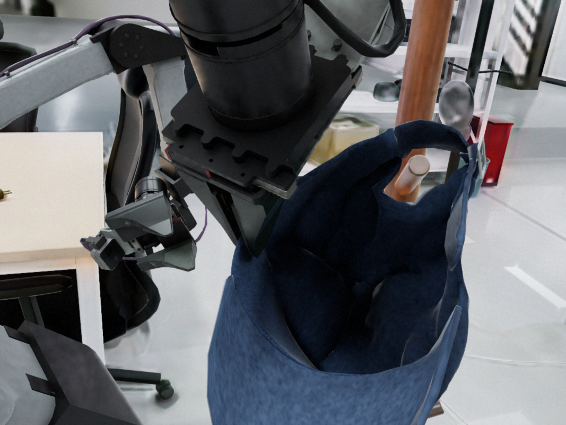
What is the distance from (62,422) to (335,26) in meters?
0.203

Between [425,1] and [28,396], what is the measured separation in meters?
0.397

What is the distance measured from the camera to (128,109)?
158.7 cm

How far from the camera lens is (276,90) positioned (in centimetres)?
24.0

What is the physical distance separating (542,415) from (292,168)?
196.3 cm

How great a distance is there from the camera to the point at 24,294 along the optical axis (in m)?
1.186

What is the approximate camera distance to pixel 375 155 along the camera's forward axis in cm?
34.5

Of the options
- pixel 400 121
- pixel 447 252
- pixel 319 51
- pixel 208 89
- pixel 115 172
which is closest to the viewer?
pixel 208 89

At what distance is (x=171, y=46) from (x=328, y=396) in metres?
0.656

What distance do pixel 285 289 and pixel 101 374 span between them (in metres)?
0.147

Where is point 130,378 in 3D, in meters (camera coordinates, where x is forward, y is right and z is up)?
(1.684, -0.494, -0.538)

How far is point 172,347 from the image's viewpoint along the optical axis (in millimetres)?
2003

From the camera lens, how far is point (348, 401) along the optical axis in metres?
0.284

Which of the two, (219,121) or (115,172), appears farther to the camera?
(115,172)

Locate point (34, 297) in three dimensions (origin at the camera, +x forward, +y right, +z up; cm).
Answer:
(123.5, -59.4, -20.3)

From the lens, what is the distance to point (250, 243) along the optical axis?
0.319 meters

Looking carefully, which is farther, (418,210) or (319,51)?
(418,210)

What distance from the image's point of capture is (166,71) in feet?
2.711

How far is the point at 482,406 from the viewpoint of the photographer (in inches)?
72.88

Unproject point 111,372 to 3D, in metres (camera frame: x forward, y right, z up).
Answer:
(1.675, -0.553, -0.515)

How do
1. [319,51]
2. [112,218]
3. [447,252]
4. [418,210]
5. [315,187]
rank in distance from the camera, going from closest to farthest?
[447,252]
[319,51]
[418,210]
[315,187]
[112,218]

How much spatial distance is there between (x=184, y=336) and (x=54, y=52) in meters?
1.513
